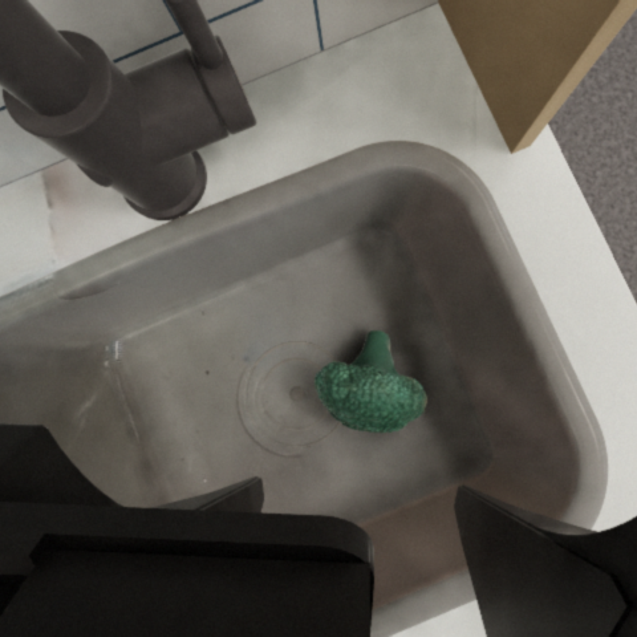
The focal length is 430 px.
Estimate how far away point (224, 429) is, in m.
0.24
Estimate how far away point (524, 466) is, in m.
0.20
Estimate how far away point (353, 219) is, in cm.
22.1
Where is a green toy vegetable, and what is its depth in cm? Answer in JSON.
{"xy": [377, 401], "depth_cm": 18.8}
